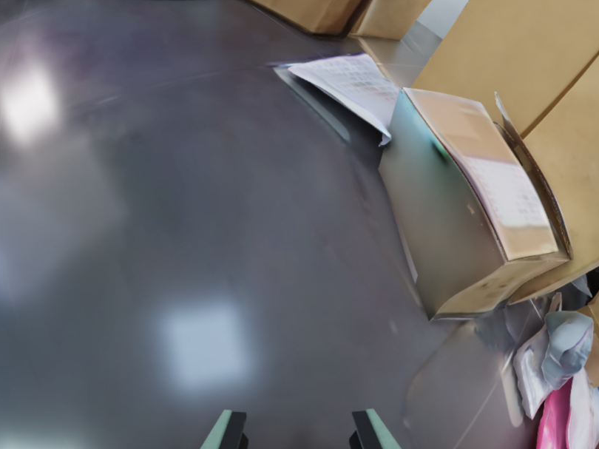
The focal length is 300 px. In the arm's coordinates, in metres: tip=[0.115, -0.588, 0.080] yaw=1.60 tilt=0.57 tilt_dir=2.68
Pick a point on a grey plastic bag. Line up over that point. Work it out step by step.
Grey plastic bag: pixel (563, 364)
Where the gripper would land: (265, 414)
Error right in the image ≈ 0.371 m
Error up in the image ≈ 0.002 m
Image right, in the arm's axes = (cos(yaw), sin(yaw)) = (cos(1.60), sin(1.60)) = (-0.029, 1.000)
Image up, in the arm's axes = (-sin(yaw), cos(yaw)) = (-1.000, -0.029)
Move = error right * image right + error up * image up = 0.371 * (-0.029, 1.000) + 0.002 * (-1.000, -0.029) = (-0.013, 0.371) m
Target = tip + move = (0.115, -0.588) + (-0.013, 0.371) = (0.102, -0.217) m
Distance to move = sqrt((-0.013)^2 + 0.371^2) = 0.371 m
Lined up before the move (within 0.02 m)? 0.371 >= 0.02, so no
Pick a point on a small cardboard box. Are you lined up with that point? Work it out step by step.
Small cardboard box: pixel (462, 181)
Where the gripper would land: (265, 414)
Error right in the image ≈ 0.155 m
Error up in the image ≈ 0.188 m
Image right, in the arm's axes = (cos(yaw), sin(yaw)) = (cos(1.60), sin(1.60)) = (-0.029, 1.000)
Image up, in the arm's axes = (-sin(yaw), cos(yaw)) = (-1.000, -0.029)
Move = error right * image right + error up * image up = 0.155 * (-0.029, 1.000) + 0.188 * (-1.000, -0.029) = (-0.192, 0.150) m
Target = tip + move = (0.115, -0.588) + (-0.192, 0.150) = (-0.077, -0.438) m
Distance to move = sqrt((-0.192)^2 + 0.150^2) = 0.244 m
Lined up (within 0.02 m)? 0.244 >= 0.02, so no
